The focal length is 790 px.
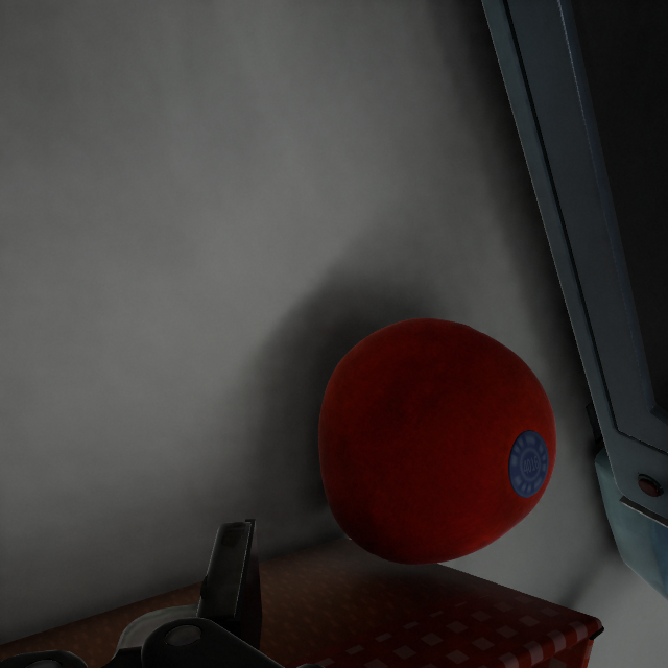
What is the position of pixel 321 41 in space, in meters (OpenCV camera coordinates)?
(-0.004, -0.090, 0.242)

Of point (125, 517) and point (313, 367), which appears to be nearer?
point (125, 517)

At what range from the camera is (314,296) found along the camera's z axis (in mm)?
270

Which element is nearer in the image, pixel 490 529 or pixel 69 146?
pixel 69 146

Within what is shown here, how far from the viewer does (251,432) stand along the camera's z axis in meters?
0.271

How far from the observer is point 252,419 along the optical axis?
269 millimetres

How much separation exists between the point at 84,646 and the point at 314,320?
0.408ft

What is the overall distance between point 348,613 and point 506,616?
4.9cm

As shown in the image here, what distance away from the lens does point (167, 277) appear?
23.4 cm

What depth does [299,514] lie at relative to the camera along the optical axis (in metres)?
0.296

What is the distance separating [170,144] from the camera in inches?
8.76

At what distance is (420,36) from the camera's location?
0.264 m

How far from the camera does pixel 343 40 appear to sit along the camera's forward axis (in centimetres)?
24.7

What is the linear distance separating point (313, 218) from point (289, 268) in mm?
18

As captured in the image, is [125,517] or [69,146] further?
[125,517]

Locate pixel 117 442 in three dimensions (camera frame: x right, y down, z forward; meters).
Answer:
(-0.066, 0.033, 0.240)

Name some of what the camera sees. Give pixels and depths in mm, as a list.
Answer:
- red stuffed tomato [428, 431]: 231 mm

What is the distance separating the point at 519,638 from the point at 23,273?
0.175 m
